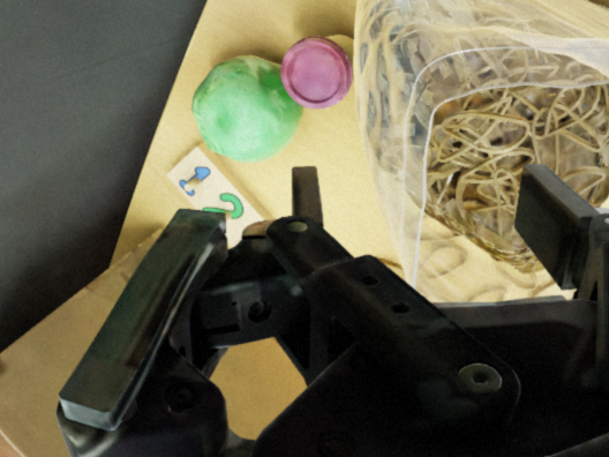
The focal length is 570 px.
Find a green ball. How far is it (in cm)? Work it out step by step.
Pixel: (238, 121)
Opposite edges: (221, 62), (271, 157)
Span in the image = sqrt((271 - 221)**2 + (157 - 62)**2) = 107 px
Actual span ~ 7.9 cm
Distance = focal length * actual span / span in the image = 570 * 7.9 / 107 = 42.1 cm
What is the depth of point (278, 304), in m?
0.12
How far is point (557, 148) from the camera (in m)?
0.25
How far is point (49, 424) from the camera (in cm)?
34.9
